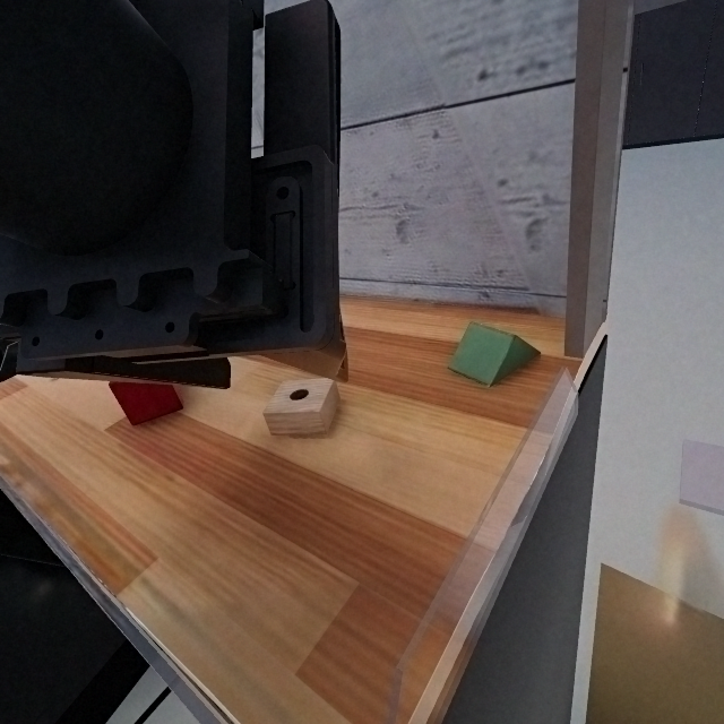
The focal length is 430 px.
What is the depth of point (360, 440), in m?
0.19
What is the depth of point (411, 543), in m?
0.14
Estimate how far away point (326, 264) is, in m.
0.10
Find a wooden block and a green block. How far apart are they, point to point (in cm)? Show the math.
Wooden block: pixel (296, 403), depth ~ 20.5 cm
Green block: pixel (479, 351), depth ~ 21.9 cm
Gap across the image ~ 9.4 cm
Depth gap = 21.9 - 20.5 = 1.4 cm
Distance = sqrt(gap across the image**2 + depth gap**2) = sqrt(9.4**2 + 1.4**2) = 9.5 cm
